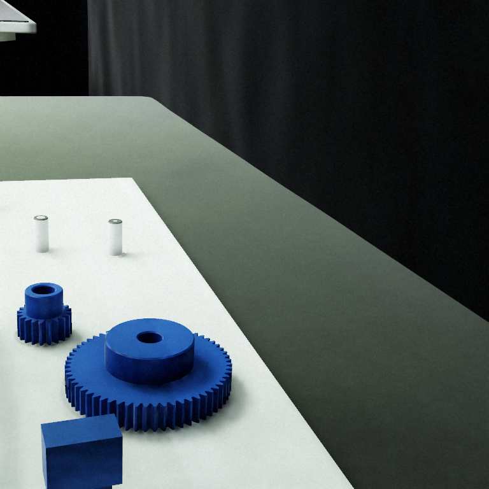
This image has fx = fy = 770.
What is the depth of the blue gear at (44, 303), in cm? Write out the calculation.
Real span ≈ 2.6 cm
Endpoints: (44, 282), (44, 343)
Span in pixels = 343 - 282 = 61 px
Distance from the camera = focal length · real span / span in pixels = 770 · 2.6 / 61 = 32.8 cm
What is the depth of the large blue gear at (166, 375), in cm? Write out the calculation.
Real span ≈ 6.0 cm
Endpoints: (64, 375), (231, 375)
Span in pixels = 231 - 64 = 167 px
Distance from the camera = focal length · real span / span in pixels = 770 · 6.0 / 167 = 27.7 cm
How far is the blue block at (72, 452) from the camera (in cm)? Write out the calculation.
Real span ≈ 2.2 cm
Endpoints: (42, 454), (122, 450)
Span in pixels = √((122 - 42)² + (454 - 450)²) = 80 px
Distance from the camera = focal length · real span / span in pixels = 770 · 2.2 / 80 = 21.2 cm
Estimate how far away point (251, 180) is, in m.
0.61
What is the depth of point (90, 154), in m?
0.66
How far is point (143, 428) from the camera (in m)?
0.26
